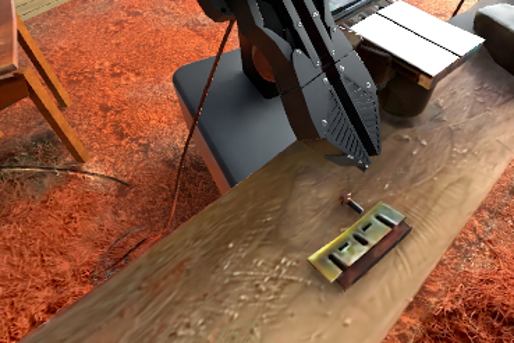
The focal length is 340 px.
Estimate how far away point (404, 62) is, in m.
0.282
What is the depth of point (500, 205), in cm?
113.0
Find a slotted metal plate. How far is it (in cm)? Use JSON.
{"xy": [365, 250], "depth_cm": 24.8}
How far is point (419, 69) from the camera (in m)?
0.274
